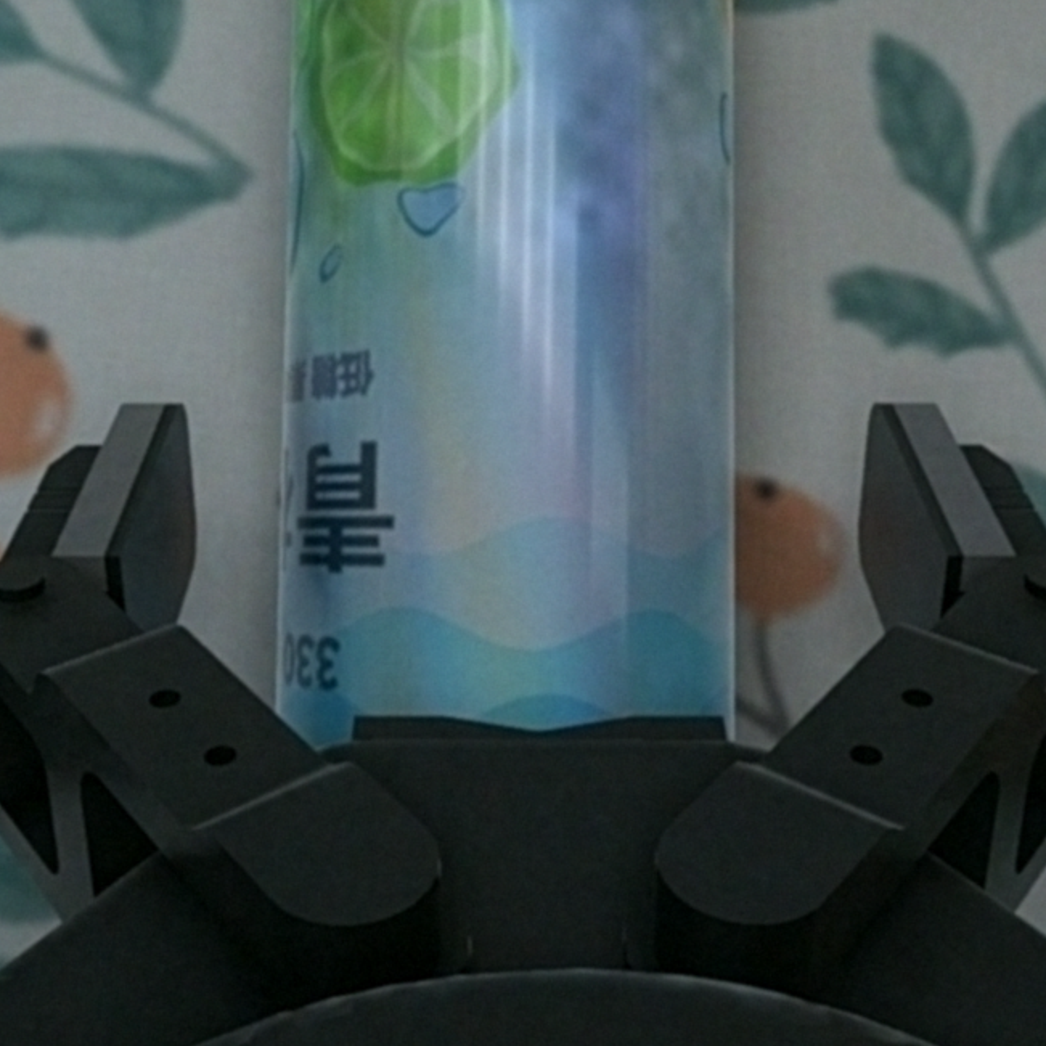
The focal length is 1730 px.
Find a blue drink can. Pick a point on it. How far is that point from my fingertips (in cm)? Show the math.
Where the fingertips would meet: at (527, 459), depth: about 20.9 cm
Blue drink can: at (479, 567), depth: about 18.7 cm
Forward = object depth - fingertip depth = 18.7 - 20.9 = -2.2 cm
Right of the fingertips: about -0.5 cm
Down from the fingertips: about 1.1 cm
Total distance = sqrt(forward^2 + right^2 + down^2) = sqrt((-2.2)^2 + (-0.5)^2 + 1.1^2) = 2.5 cm
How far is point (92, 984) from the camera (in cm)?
11.7
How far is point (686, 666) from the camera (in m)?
0.194
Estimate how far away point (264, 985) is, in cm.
11.5
